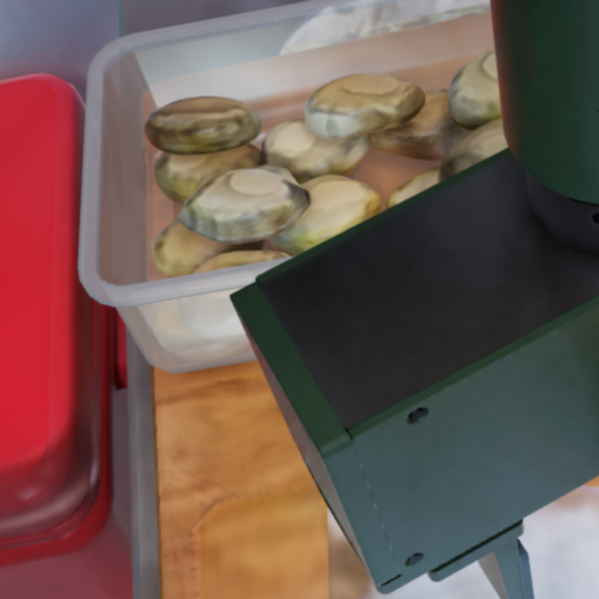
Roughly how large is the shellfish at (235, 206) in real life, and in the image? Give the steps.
Physical span ≈ 6.3 cm
Opposite edges: (177, 217), (310, 194)
Span in the image = √((310 - 177)² + (217 - 194)²) = 135 px
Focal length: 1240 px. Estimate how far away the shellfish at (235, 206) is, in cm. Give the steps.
Depth = focal length · physical span / span in the image = 1240 · 6.3 / 135 = 57.9 cm
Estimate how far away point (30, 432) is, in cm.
104.3
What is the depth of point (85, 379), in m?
1.113
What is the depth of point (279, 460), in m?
0.540
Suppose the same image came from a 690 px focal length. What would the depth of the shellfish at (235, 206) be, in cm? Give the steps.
Depth = focal length · physical span / span in the image = 690 · 6.3 / 135 = 32.2 cm
